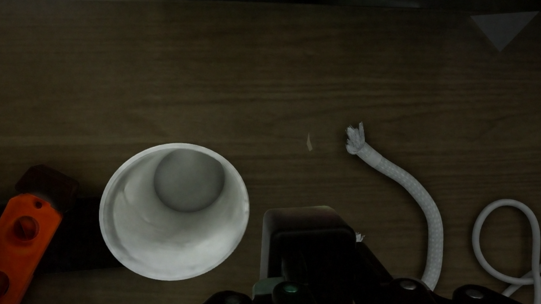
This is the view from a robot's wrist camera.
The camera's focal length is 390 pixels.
Does the cup at (200, 219) lie beyond 130 millimetres of the camera? Answer yes or no.
Answer:
Yes.
How far is the orange spirit level at (18, 250) from where the picture was taken, in mm? Just the number.
Answer:
312
How far is the thin white rope at (527, 278) from me, looking through this camera, in mm? Just the number.
Answer:
373
Distance between the orange spirit level at (18, 250) and the cup at (200, 219) please
Measure in mm. Just the number.
Answer:
147
I want to know how far the thick white rope at (429, 273) is from the camera. Measure in mm. Just the number.
Answer:
362
What's the distance between pixel (192, 59) and the thin white rope at (527, 278), in mm? Just the number.
Answer:
372
At what distance from the camera does pixel (442, 80) appear, in mm? Just the number.
Answer:
352
How far does pixel (214, 298) lie from the point of view of this shot, in mm? Just the number.
Answer:
116
